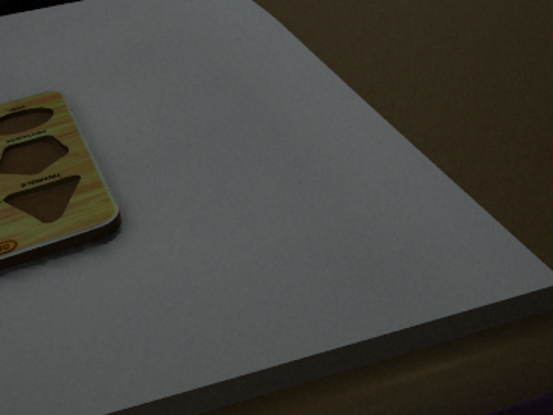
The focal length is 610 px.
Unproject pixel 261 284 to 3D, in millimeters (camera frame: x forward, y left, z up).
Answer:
(292, 8, -37)

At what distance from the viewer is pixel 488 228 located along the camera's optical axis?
321mm

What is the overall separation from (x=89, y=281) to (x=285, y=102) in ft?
0.671

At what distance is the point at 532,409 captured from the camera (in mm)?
247

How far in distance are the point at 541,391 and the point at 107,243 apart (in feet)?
0.700

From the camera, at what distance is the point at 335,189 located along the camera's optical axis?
1.151 ft

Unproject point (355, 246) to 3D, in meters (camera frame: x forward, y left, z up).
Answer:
(0.312, -0.039, -0.020)

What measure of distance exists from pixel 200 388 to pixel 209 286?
5.9 cm

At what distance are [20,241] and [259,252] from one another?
0.413 ft

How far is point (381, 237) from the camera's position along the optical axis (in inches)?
12.50

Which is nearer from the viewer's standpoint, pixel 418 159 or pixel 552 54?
pixel 418 159

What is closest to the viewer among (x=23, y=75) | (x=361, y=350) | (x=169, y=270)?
(x=361, y=350)

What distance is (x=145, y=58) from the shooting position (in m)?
0.505

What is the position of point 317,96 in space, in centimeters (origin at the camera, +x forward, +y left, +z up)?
(44.0, -2.8, 7.8)

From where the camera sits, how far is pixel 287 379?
0.262m

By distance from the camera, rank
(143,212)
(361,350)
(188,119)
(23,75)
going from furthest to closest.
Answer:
(23,75) > (188,119) > (143,212) > (361,350)

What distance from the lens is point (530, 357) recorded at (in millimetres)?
278

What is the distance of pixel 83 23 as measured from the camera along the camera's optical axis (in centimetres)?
59.5

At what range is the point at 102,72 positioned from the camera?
1.600 feet

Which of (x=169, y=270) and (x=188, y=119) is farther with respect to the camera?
(x=188, y=119)

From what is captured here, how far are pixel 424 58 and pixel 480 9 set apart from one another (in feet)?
0.392

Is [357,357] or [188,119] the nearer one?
[357,357]

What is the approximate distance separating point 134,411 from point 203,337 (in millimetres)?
44
